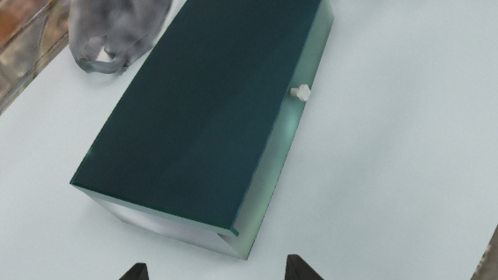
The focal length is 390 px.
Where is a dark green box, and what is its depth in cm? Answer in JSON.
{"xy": [219, 88], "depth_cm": 26.4}
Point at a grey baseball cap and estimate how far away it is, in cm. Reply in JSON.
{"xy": [126, 2], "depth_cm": 43.5}
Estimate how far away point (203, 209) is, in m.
0.209
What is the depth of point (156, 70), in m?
0.309
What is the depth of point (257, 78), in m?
0.254
